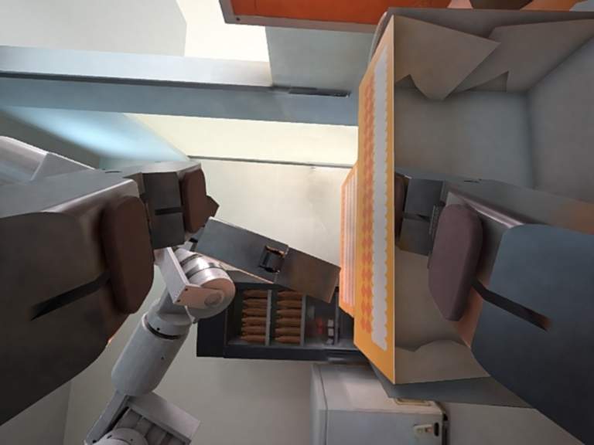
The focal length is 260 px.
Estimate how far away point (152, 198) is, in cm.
10.7
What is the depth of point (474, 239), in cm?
5.9
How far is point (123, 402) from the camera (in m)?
0.494
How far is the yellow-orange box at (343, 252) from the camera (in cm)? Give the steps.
Real size ≈ 17.0 cm
Opposite edges: (343, 309), (344, 181)
Size in the image = √((344 − 343)² + (309 − 181)²) = 128 px
Distance = focal length × real size ÷ size in the image = 260 × 17.0 ÷ 128 = 34.5 cm
